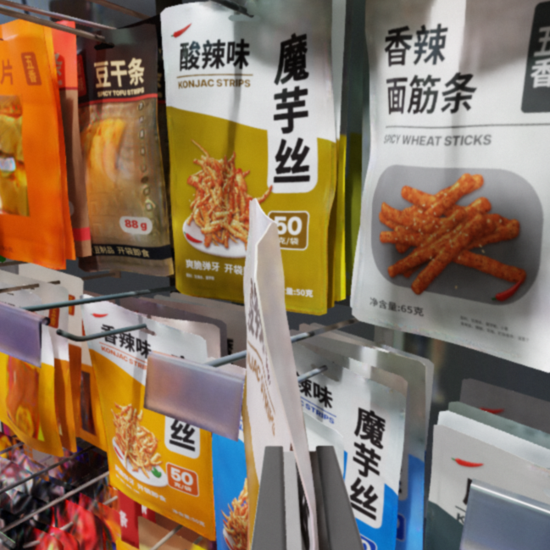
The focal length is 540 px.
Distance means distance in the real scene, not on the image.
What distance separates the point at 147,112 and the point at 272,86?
0.139 m

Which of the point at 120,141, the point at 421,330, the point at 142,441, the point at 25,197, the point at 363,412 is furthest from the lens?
the point at 142,441

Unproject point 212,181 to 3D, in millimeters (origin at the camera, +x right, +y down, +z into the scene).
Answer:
(-56, -84, 486)

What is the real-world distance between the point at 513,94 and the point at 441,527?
315 millimetres

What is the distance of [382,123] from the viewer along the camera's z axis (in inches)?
15.21

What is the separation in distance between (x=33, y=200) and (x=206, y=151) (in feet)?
0.739

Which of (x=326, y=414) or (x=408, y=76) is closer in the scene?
(x=408, y=76)

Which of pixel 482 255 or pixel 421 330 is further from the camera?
pixel 421 330

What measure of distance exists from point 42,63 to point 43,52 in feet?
0.038

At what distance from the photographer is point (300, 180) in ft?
1.442

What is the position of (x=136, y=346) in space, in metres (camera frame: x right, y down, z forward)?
(-0.160, 0.082, 0.616)

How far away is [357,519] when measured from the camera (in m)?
0.523

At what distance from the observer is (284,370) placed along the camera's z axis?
0.288 ft

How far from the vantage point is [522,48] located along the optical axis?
30.6 centimetres

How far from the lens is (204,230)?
1.649ft

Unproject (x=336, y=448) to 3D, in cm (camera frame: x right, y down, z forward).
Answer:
(4.3, 12.3, 38.0)

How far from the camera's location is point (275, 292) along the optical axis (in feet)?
0.311

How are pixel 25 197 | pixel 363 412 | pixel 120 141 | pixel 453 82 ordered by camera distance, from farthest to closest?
pixel 25 197 → pixel 120 141 → pixel 363 412 → pixel 453 82

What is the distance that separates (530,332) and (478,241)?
6.4 cm

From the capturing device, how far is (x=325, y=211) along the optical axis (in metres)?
0.433

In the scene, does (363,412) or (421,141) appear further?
(363,412)

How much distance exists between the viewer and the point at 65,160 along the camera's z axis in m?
0.566

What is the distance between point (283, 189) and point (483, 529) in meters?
0.286
